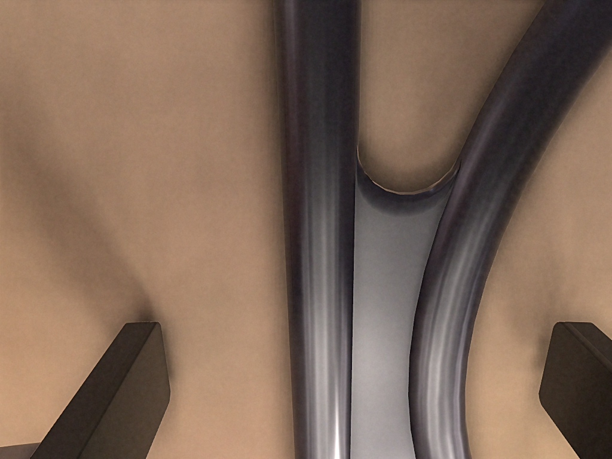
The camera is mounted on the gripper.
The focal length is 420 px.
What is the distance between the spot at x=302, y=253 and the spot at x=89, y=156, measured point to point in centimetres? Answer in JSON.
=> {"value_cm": 4.5}
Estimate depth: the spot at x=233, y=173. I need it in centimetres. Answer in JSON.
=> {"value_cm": 8.2}
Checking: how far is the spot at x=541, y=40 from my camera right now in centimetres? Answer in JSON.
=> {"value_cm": 6.8}
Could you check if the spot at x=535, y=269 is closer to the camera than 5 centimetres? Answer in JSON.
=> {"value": false}
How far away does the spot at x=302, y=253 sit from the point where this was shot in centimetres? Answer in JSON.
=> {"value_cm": 8.0}
